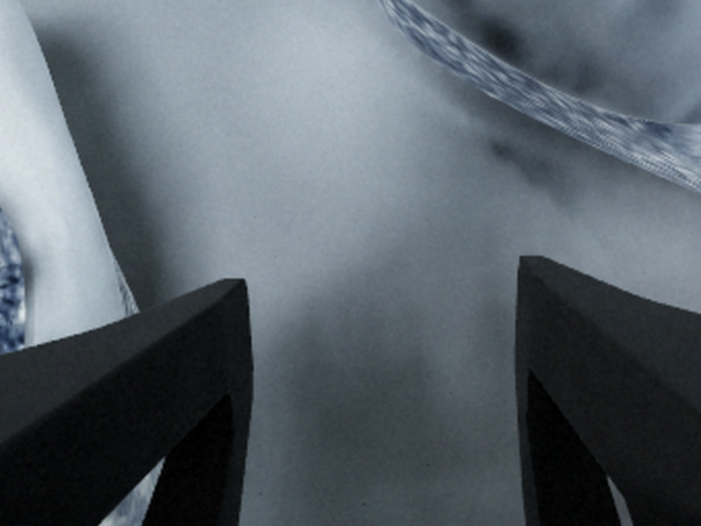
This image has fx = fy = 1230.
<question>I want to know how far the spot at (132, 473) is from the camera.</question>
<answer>~3.6 inches</answer>
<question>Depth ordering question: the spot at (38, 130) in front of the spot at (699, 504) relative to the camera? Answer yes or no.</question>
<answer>No</answer>
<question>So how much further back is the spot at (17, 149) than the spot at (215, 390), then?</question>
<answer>~2.7 inches</answer>
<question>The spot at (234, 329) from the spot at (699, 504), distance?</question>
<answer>~2.8 inches</answer>
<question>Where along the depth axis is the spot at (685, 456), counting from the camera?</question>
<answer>~2.5 inches</answer>
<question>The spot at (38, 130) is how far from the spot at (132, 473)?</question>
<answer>~4.3 inches</answer>
